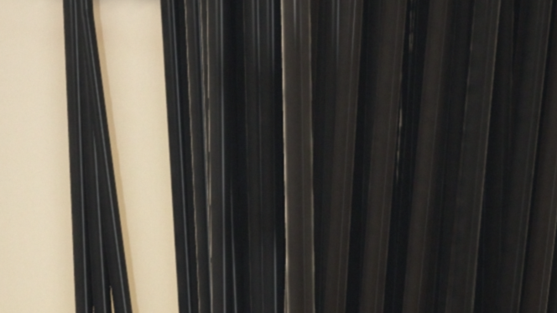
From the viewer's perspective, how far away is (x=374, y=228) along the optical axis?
0.337 ft

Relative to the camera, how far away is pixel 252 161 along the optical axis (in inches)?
4.36

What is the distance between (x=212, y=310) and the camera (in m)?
0.114

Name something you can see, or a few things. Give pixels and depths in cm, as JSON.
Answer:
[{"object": "black spoke", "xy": [298, 294], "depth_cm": 8.8}]

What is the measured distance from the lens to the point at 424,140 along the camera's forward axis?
10.1 cm

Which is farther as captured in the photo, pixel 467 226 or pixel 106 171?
pixel 106 171

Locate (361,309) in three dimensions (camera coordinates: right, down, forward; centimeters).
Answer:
(0.9, 1.7, 10.5)

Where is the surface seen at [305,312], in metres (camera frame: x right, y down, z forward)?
(0.003, 0.015, 0.088)

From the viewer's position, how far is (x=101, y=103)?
0.399 ft

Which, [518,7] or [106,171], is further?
[106,171]

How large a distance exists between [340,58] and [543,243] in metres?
0.029

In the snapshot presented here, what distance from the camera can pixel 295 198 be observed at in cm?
8.6

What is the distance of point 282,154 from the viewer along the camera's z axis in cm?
11.3

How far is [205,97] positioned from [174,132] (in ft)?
0.039

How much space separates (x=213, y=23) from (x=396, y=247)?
0.034 metres

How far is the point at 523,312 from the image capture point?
10.2 cm

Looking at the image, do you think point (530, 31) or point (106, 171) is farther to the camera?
point (106, 171)
